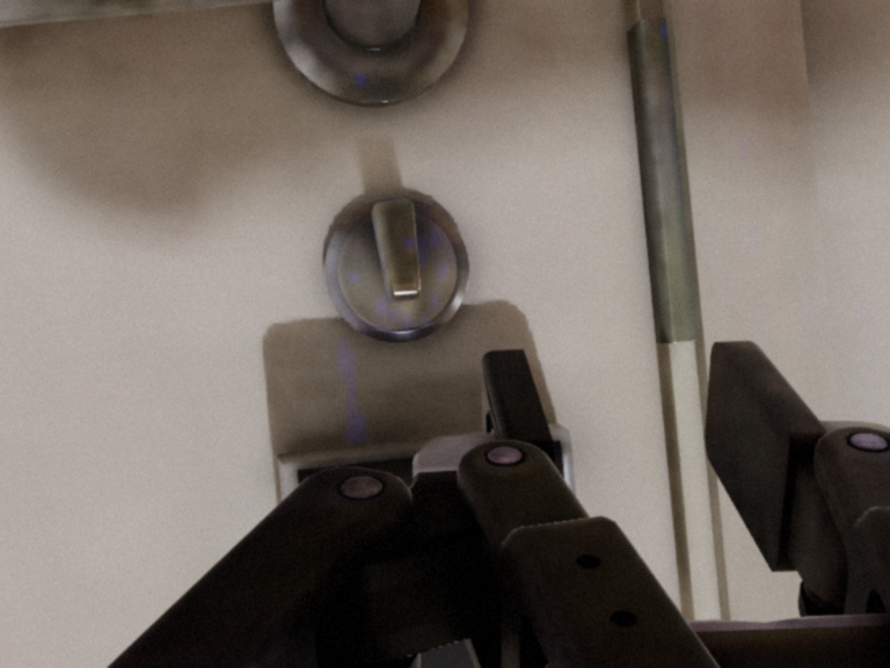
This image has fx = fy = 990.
closer to fingertips, pixel (562, 157) vs pixel (26, 2) - Pixel (562, 157)
tool tip to pixel (296, 466) along axis - 52 mm
pixel (296, 466) offset above or below gripper aim (wrist camera) - Down 41 mm
TCP lateral offset to pixel (296, 466) - Left 63 mm
